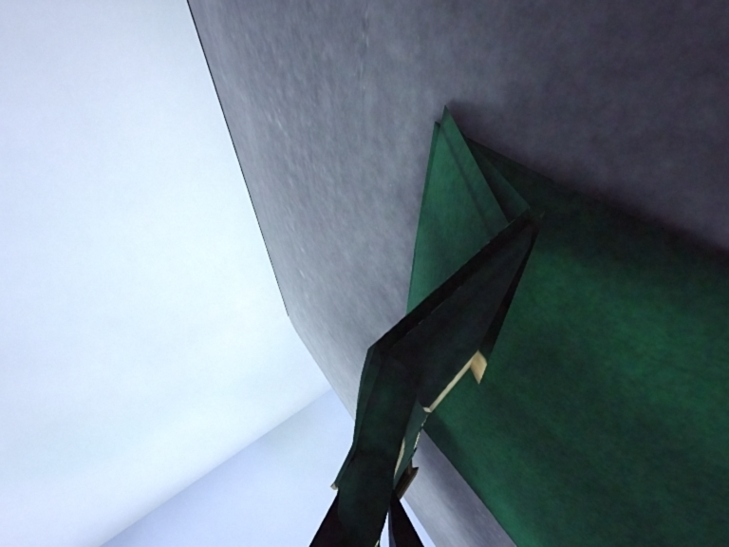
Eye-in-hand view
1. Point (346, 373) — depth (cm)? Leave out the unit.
59.5
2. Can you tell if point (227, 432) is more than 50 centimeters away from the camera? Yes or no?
Yes.
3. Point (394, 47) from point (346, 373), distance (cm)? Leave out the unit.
53.5
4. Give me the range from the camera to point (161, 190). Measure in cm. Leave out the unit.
50.1
